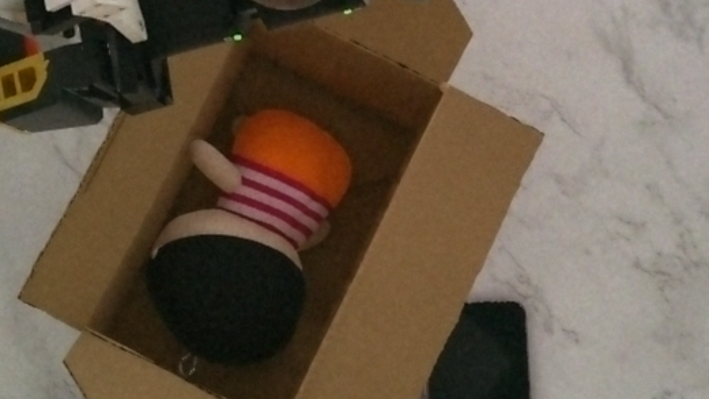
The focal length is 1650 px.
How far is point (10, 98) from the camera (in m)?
0.757
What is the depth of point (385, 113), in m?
1.138
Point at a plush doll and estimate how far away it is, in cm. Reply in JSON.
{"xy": [215, 260], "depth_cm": 102.9}
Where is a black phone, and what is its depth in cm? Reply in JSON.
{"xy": [490, 337], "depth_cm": 112.9}
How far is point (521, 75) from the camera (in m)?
1.172
